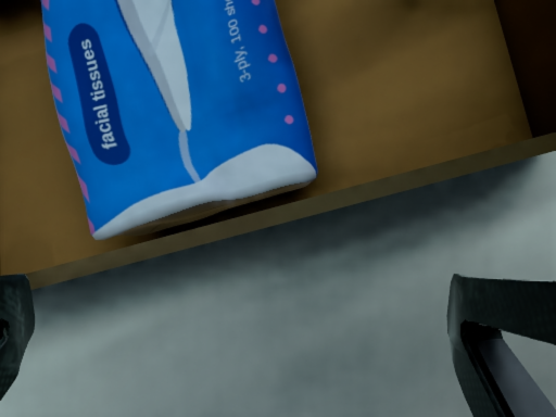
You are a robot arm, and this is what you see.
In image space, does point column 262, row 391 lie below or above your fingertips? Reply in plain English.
In the image, point column 262, row 391 is below the fingertips.
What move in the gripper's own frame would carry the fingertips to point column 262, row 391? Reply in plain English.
Move the gripper 0.002 metres to the right, 0.089 metres down and 0.085 metres forward.
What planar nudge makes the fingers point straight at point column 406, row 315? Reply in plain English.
0.072 metres to the right and 0.051 metres down.
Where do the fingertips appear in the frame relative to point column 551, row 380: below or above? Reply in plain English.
In the frame, the fingertips are above point column 551, row 380.
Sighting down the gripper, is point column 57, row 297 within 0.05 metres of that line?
Nope.
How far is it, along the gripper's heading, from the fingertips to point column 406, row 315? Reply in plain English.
0.091 metres or so.
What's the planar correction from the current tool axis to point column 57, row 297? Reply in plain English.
To line the gripper up with point column 57, row 297 in its own frame, it should move 0.103 metres to the left and 0.046 metres down.
